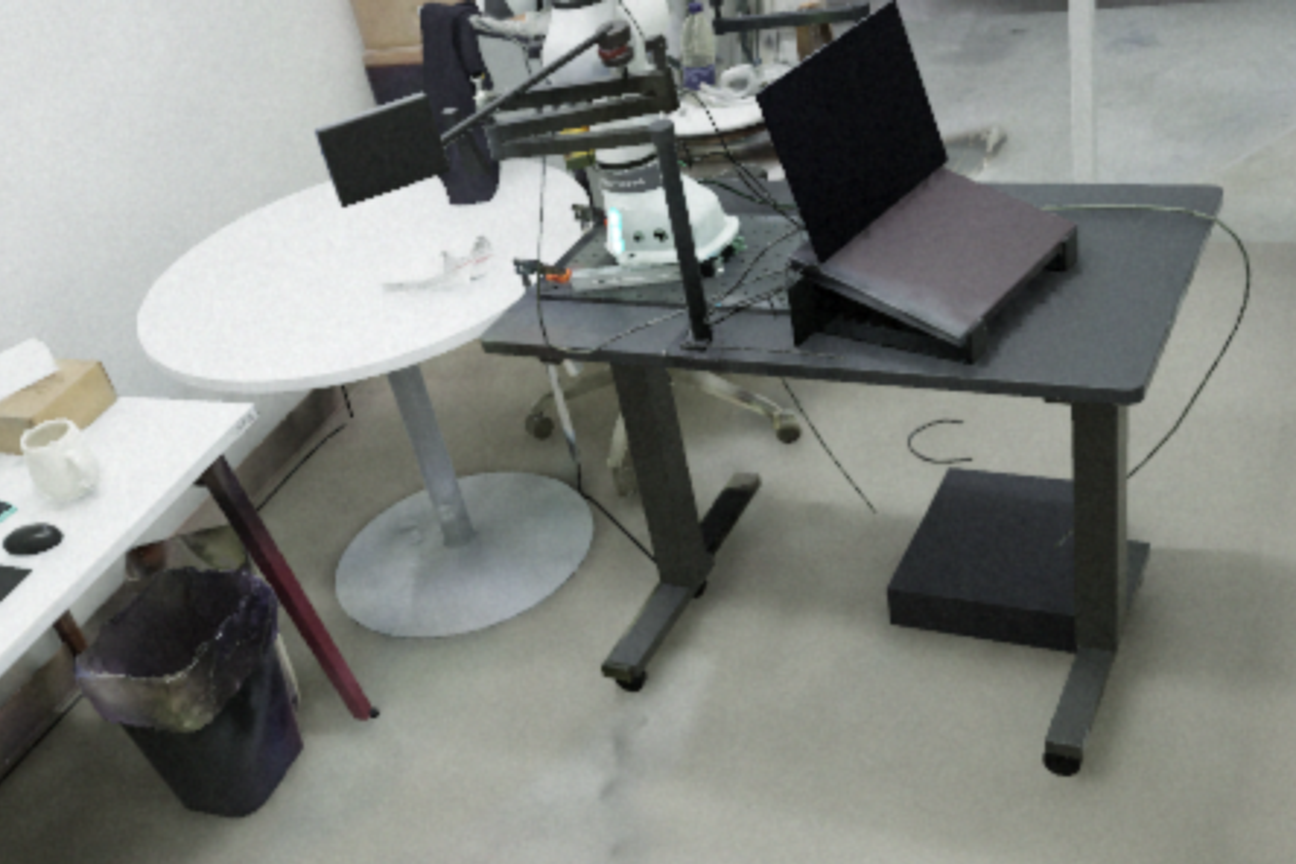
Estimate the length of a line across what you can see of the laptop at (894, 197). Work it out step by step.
Actual size ≈ 44.1 cm
Edges: (790, 70), (992, 317)
Apparent size = sqrt((992 - 790)^2 + (317 - 70)^2) = 319 px
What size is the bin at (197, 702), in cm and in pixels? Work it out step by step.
Actual size ≈ 43.9 cm
Edges: (134, 597), (291, 766)
Apparent size = sqrt((291 - 134)^2 + (766 - 597)^2) = 231 px
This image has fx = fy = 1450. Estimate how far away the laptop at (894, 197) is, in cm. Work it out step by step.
Distance from the camera = focal length * actual size / apparent size = 1450 * 44.1 / 319 = 200.5 cm
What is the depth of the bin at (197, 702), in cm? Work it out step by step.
Distance from the camera = focal length * actual size / apparent size = 1450 * 43.9 / 231 = 275.6 cm
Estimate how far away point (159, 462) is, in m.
2.354
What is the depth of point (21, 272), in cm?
294.3
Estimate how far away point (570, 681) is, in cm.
287.0
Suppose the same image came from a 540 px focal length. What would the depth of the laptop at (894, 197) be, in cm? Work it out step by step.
Distance from the camera = focal length * actual size / apparent size = 540 * 44.1 / 319 = 74.7 cm
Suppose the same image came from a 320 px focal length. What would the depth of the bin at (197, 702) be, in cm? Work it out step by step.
Distance from the camera = focal length * actual size / apparent size = 320 * 43.9 / 231 = 60.8 cm
